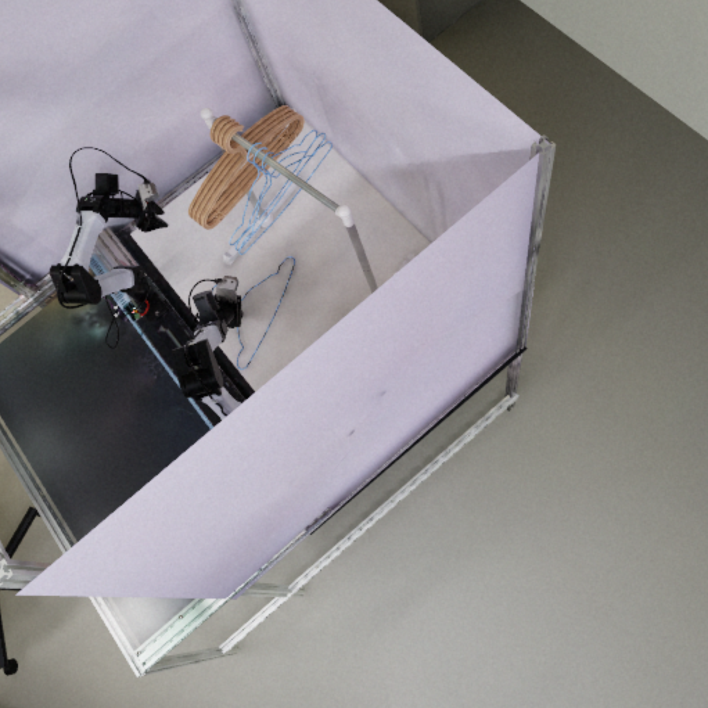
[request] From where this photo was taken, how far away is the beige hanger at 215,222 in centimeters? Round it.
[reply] 197
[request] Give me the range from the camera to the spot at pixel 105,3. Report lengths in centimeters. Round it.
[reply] 187
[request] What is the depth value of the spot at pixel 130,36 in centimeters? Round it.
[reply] 198
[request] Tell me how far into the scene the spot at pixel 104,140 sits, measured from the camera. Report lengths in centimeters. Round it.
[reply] 218
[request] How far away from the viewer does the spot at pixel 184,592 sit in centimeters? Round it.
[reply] 169
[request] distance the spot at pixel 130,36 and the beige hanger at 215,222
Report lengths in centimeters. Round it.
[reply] 56
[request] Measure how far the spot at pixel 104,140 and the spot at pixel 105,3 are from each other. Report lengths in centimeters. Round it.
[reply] 43
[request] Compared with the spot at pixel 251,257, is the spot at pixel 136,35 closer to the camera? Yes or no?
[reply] yes
